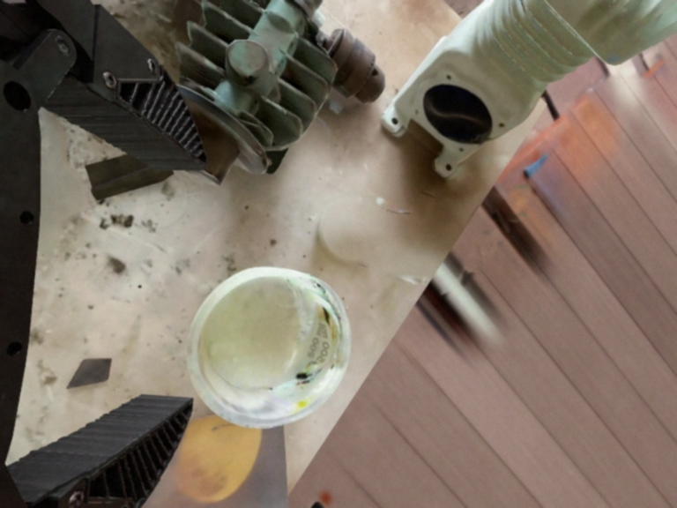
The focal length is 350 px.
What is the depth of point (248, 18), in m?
0.27
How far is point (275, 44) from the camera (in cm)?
25.6
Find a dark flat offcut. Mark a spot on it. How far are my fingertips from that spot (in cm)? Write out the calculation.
Where the fingertips would meet: at (198, 280), depth ≈ 18.8 cm
Dark flat offcut: at (89, 376), depth ≈ 32.4 cm
Ahead = object depth - fingertip depth = 32.4 - 18.8 = 13.6 cm
Right of the fingertips ≈ -15.5 cm
Down from the fingertips ≈ 9.9 cm
Straight-line distance = √(ahead² + right² + down²) = √(13.6² + (-15.5)² + 9.9²) = 22.9 cm
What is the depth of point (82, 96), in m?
0.10
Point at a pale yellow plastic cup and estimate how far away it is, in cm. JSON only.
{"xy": [300, 333], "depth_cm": 25.8}
